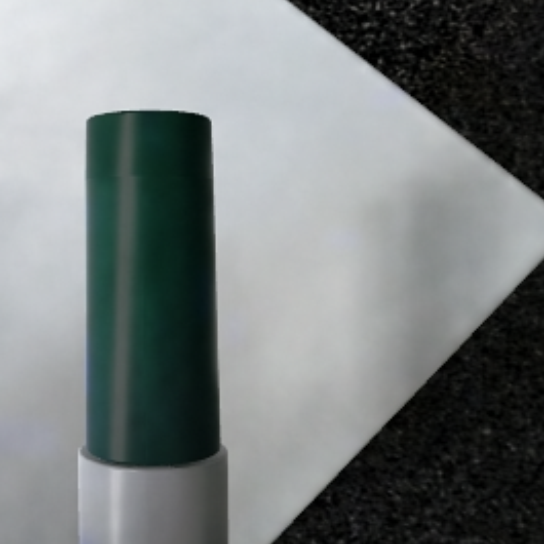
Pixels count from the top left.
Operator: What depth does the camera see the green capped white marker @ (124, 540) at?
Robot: Estimated at 97 mm.
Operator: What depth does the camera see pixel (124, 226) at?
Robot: Estimated at 97 mm.
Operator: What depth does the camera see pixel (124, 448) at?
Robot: Estimated at 98 mm.
